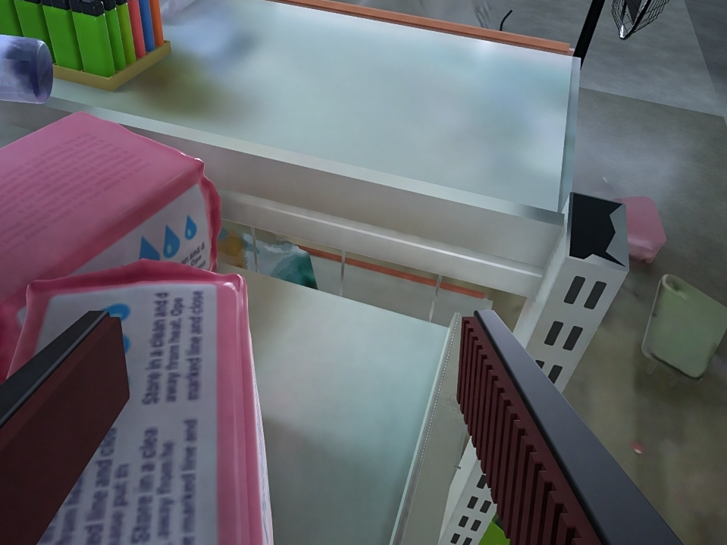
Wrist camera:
**Question:** Find the left/right offset of the green lighter located at (91, 9) relative to the tips of the gripper. Reply in plain English.
**Answer:** 149 mm left to line up with the green lighter located at (91, 9).

**Question:** What is the forward (approach-axis) distance from the jaw tips to the green lighter located at (91, 9)? Tell me briefly.
**Answer:** 277 mm in the pointing direction.

**Question:** lateral delta fingertips to the point at (54, 277)
Tell me briefly.
**Answer:** Something like 108 mm left.

**Question:** The point at (157, 269), left of the hand or right of it? Tell me briefly.
**Answer:** From what I can see, left.

**Question:** Along the gripper's pointing direction, would the point at (54, 277) lie beyond a 170 mm advance? (yes/no)
**Answer:** No

**Question:** How much more forward travel do the fingers need to be level with the point at (157, 269)? Tell me briefly.
**Answer:** About 80 mm, forward only.

**Question:** What up/down adjustment of the end effector, in its own frame, centers it on the green lighter located at (91, 9)? Tell me briefly.
**Answer:** 100 mm up in the wrist view.

